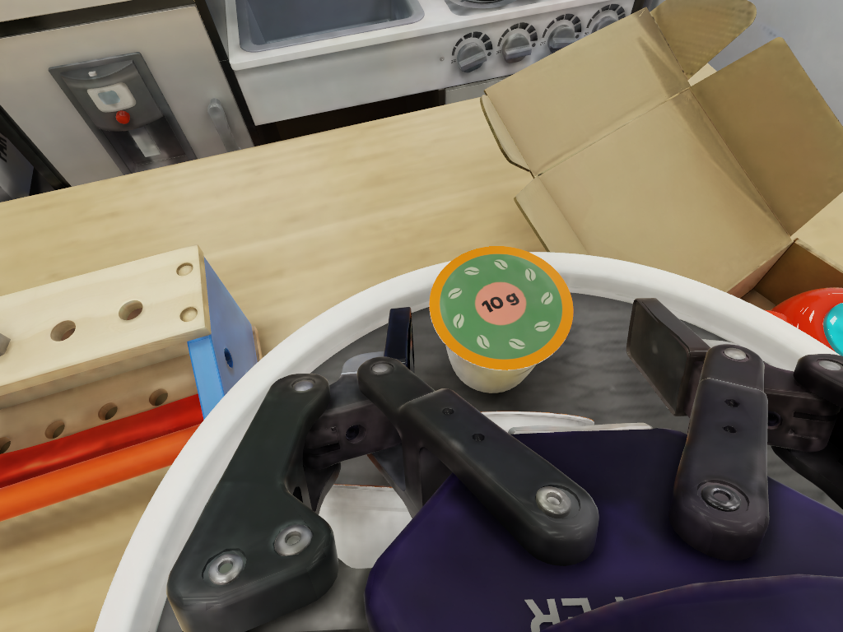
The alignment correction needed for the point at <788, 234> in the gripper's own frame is 9.8 inches to the right and 1.1 inches down.
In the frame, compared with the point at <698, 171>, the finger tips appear lower.
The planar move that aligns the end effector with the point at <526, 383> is 0.4 inches to the right and 1.5 inches down.
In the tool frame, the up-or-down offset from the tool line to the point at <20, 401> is 6.1 inches down.
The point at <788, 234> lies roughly 12.8 inches from the fingertips.
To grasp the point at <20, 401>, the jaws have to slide left.
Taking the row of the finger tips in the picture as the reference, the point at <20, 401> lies below it.
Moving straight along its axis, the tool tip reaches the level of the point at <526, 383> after 0.5 inches.
